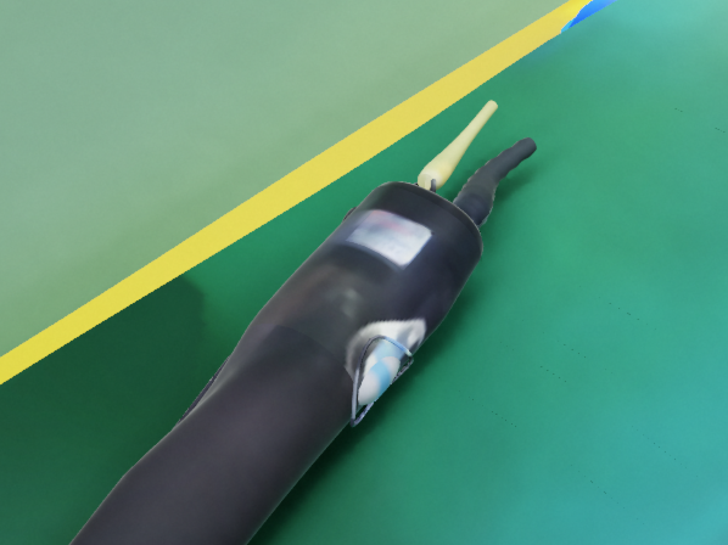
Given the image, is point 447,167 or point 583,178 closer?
point 447,167

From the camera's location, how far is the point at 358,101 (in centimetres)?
186.9

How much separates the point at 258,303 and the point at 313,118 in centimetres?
129.6

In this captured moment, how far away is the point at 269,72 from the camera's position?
6.265 feet

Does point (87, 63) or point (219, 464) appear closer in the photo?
point (219, 464)

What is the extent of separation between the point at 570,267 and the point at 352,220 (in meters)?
0.083

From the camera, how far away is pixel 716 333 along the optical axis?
21.72 inches

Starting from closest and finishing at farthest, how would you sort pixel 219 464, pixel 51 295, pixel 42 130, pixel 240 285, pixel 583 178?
pixel 219 464
pixel 240 285
pixel 583 178
pixel 51 295
pixel 42 130

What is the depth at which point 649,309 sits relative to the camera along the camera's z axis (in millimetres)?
560

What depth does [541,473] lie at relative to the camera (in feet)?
1.674

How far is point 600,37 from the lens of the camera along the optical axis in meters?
0.671

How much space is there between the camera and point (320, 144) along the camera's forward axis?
1.816 meters

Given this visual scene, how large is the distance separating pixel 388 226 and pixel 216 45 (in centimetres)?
145.0

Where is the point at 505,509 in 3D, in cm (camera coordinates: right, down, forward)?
(4.1, 6.9, 50.1)

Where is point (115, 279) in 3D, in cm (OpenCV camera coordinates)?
(-24.1, 0.6, 166.9)

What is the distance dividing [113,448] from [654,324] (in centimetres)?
17.6

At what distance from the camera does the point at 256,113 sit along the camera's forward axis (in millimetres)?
1856
